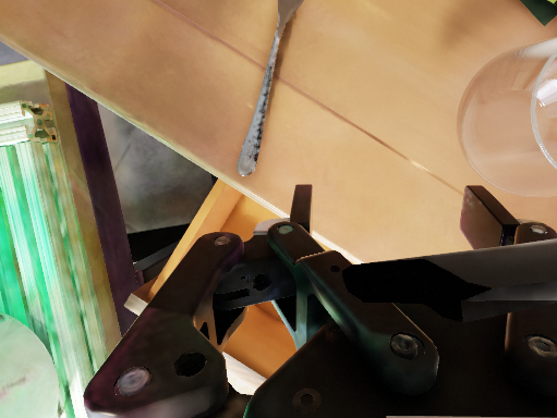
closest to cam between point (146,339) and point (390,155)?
point (146,339)
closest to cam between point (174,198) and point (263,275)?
point (263,275)
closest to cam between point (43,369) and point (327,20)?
point (327,20)
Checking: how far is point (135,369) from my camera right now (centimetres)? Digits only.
7.7
